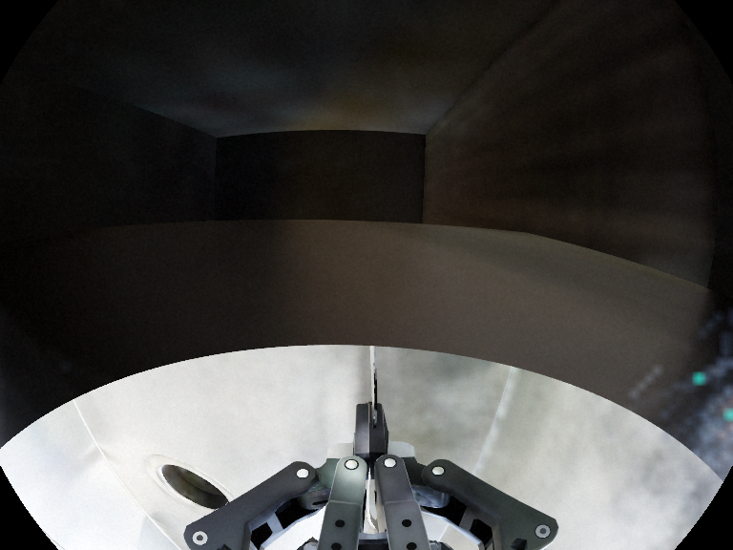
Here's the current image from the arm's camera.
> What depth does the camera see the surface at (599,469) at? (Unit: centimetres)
approximately 6.8 cm
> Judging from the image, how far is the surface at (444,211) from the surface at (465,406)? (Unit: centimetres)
approximately 41.2 cm
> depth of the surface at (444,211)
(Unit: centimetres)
approximately 51.4 cm
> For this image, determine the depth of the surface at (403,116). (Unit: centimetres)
approximately 53.2 cm
